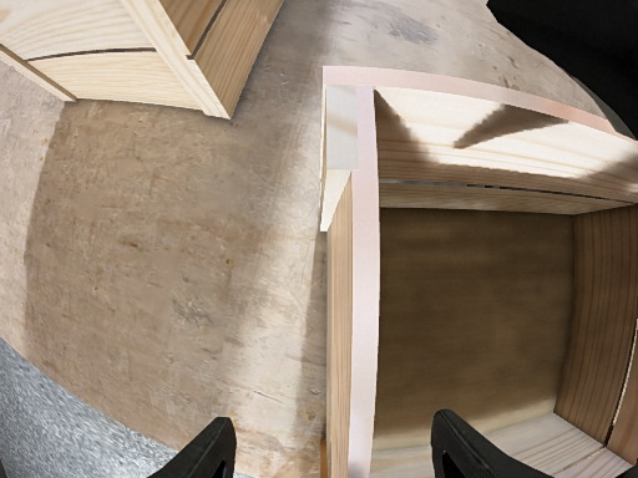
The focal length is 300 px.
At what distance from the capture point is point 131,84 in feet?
0.84

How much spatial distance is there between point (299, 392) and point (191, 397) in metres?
0.13

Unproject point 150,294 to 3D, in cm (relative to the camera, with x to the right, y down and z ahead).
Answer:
(-19.0, 6.2, 29.9)

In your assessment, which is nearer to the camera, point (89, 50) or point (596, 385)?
point (89, 50)

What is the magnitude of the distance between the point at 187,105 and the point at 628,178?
1.358 ft

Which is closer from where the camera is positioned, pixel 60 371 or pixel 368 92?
pixel 368 92

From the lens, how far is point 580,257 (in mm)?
287

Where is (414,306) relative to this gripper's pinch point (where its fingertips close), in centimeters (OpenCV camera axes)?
(9.3, 0.5, 20.7)

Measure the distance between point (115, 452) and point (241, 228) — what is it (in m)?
1.77

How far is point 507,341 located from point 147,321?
41.9 centimetres

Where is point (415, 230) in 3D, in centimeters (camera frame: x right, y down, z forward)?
(9.9, -0.8, 29.8)

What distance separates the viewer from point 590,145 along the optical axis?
3.50 inches

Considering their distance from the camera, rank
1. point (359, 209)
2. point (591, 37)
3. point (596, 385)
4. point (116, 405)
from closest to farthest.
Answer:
1. point (591, 37)
2. point (359, 209)
3. point (596, 385)
4. point (116, 405)

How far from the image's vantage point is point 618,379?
0.19 m

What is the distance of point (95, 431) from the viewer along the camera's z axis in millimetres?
1090

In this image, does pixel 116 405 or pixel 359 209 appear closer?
pixel 359 209

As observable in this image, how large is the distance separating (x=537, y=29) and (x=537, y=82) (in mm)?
478

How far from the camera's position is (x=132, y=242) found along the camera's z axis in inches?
11.84

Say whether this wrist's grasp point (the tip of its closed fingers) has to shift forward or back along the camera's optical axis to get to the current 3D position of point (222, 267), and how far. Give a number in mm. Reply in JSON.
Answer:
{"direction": "forward", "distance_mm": 212}

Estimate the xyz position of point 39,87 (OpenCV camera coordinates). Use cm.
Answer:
(-48.2, -26.1, 31.0)

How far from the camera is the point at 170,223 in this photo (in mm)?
302

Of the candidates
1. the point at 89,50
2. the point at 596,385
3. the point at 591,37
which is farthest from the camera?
the point at 596,385

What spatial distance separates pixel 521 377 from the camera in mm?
291

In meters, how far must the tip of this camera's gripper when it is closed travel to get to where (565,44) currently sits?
0.11

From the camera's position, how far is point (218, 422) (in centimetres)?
8.1

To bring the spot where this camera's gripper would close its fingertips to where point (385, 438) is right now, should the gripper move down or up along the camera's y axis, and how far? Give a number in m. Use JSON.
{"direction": "down", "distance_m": 0.166}

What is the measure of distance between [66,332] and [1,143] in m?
0.38
